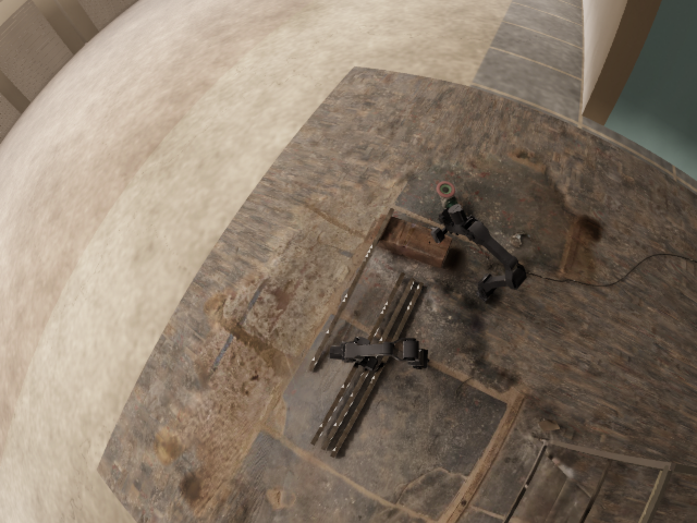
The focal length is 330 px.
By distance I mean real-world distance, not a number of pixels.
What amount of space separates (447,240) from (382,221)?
342mm

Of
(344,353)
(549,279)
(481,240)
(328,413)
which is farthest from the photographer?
(549,279)

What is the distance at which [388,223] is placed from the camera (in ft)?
5.556

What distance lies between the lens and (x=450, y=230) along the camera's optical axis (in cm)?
134.5

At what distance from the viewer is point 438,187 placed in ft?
5.630

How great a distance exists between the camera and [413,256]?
1.679 metres

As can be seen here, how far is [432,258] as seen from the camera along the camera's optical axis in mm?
1599

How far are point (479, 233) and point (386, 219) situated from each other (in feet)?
1.873

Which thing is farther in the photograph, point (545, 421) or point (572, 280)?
point (572, 280)

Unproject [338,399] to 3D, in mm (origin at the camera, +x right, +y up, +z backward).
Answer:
(-48, -633, -1446)

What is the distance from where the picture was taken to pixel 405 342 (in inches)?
45.34

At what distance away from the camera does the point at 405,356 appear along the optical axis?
1.130 metres

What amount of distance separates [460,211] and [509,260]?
26.4 cm

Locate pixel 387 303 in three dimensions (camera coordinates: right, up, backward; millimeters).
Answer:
(185, -201, -1586)

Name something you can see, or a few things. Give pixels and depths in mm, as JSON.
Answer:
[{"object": "metal bar", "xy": [323, 423], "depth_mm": 1411}, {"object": "green angle grinder", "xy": [450, 198], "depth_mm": 1712}, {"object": "brown wooden block", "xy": [403, 234], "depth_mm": 1656}]

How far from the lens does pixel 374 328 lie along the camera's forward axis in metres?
1.549

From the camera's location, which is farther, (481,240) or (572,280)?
(572,280)

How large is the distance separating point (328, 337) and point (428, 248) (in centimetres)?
64.7
